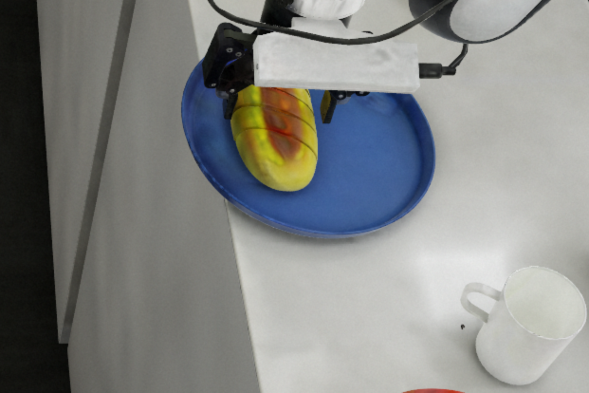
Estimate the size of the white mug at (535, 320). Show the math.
True span ≈ 10.0 cm
Opposite edges: (476, 340), (586, 305)
Span in pixels = √((586 - 476)² + (340 - 305)²) = 115 px
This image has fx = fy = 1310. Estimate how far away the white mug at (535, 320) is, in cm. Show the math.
Distance = focal length × true span / span in pixels = 1310 × 10.0 / 115 = 113.9 cm
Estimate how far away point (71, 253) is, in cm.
208.0
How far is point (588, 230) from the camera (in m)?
1.255
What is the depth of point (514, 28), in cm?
98.4
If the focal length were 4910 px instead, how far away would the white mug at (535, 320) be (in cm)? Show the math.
Distance = focal length × true span / span in pixels = 4910 × 10.0 / 115 = 427.0 cm
